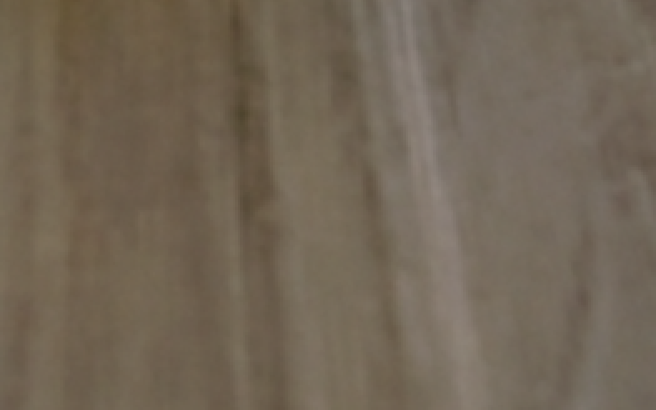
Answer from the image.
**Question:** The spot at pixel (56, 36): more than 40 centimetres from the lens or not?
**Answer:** No

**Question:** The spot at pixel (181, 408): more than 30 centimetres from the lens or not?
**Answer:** No

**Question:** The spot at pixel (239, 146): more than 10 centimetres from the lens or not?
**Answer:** Yes

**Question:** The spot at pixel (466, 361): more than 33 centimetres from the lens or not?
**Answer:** No

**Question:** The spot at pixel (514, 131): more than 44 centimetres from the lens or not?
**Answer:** No

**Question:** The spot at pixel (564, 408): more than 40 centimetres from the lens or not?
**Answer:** No

